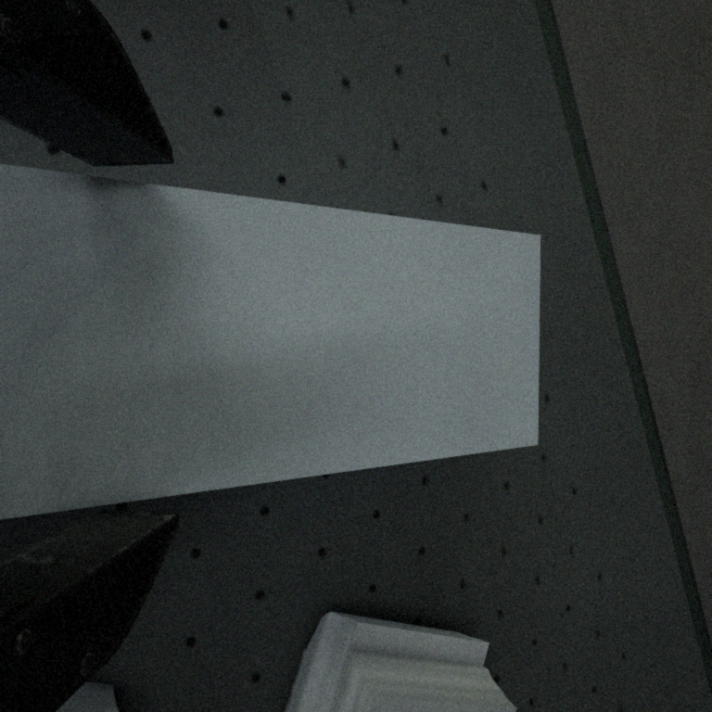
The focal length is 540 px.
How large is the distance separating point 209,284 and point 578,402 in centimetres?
32.8

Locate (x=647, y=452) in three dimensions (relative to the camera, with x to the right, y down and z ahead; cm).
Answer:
(24.9, 8.3, 46.3)

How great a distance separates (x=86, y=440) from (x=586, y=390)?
367 mm

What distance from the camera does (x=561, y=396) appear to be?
408 millimetres

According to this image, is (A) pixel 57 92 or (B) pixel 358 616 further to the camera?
(B) pixel 358 616

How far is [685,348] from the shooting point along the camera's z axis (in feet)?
1.608

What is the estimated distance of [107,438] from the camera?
0.167 meters

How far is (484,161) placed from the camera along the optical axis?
1.198 ft

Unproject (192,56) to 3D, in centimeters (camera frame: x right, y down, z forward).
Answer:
(-8.1, -14.9, 26.9)

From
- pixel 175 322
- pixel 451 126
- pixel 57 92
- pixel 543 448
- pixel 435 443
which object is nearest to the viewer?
pixel 57 92

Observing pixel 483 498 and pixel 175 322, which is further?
pixel 483 498

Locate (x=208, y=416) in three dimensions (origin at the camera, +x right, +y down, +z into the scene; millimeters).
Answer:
(-50, 20, 182)

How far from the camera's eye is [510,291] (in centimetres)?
24.9

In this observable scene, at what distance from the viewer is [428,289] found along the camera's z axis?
0.743 ft

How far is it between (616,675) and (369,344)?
1.365 feet

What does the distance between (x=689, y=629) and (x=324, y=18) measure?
0.583 meters

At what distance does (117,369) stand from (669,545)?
19.71 inches

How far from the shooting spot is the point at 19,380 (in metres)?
0.156

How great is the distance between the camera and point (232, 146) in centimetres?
28.0

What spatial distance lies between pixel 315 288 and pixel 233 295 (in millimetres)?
31

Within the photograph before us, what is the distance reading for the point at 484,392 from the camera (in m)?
0.243

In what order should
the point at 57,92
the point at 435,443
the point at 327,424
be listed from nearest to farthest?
the point at 57,92 → the point at 327,424 → the point at 435,443

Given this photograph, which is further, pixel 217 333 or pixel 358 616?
pixel 358 616
